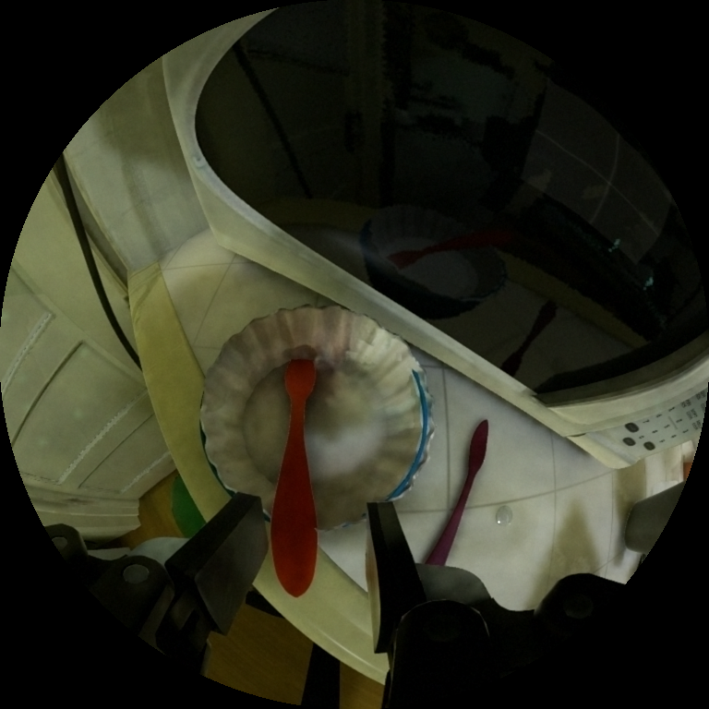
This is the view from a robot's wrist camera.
[request] Left or right: where is the red utensil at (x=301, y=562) relative to the jaws?
(1) right (2) left
[reply] (2)
[request] Straight-line distance, gripper fingertips to the purple spoon?
(1) 7 inches (2) 14 inches (3) 10 inches (4) 5 inches
[reply] (4)
[request] Identify whether pixel (x=188, y=270) is left or right of the gripper in the image.
(1) right (2) left
[reply] (2)
[request] How far does the hand have to reach forward to get level with pixel (x=253, y=438)?
(1) 6 inches (2) 11 inches (3) 3 inches (4) 2 inches
[reply] (3)
[request] Operator check: pixel (x=253, y=438) left or right of TCP?
(1) left (2) right
[reply] (1)
[request] Pixel (x=188, y=270): how far above or below the gripper axis, as the wrist camera sees it?
(1) up: 6 inches (2) down: 6 inches
[reply] (1)
